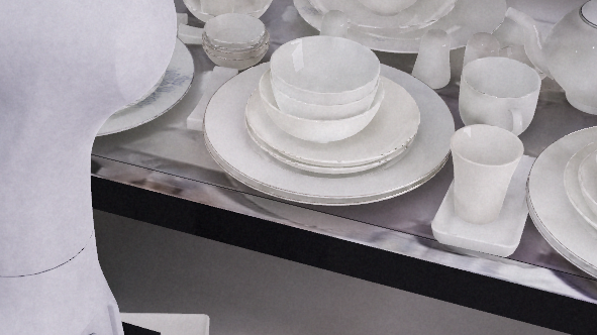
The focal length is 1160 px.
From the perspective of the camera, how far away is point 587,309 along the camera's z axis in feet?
3.596

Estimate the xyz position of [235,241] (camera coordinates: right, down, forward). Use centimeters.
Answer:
(-6.5, 7.7, 120.6)

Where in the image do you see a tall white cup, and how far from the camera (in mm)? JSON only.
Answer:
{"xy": [498, 153], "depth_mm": 1169}

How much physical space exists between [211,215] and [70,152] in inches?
15.81

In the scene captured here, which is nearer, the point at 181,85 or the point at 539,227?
the point at 539,227

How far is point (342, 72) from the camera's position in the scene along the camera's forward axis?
1.247 meters

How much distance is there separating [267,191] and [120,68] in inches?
17.36

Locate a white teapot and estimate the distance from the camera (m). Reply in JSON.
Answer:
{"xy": [584, 70], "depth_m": 1.280}

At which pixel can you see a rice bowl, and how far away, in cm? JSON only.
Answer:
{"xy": [339, 82], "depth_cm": 124.7}

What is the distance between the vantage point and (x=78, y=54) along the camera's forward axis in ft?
2.388

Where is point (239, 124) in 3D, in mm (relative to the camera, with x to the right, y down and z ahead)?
(-63, -46, 1252)

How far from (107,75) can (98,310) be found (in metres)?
0.246

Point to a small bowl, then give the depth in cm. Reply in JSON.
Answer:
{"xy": [219, 29], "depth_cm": 140.3}

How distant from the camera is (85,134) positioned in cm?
79.7

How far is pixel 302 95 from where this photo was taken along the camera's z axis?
45.59 inches

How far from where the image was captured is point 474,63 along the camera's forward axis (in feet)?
4.223

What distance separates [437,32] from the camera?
53.20 inches

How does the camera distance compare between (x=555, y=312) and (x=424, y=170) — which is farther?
(x=424, y=170)

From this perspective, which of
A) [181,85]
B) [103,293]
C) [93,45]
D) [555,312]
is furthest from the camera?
[181,85]

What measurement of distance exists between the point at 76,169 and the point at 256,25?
60.5 cm

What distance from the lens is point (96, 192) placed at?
1.236 m
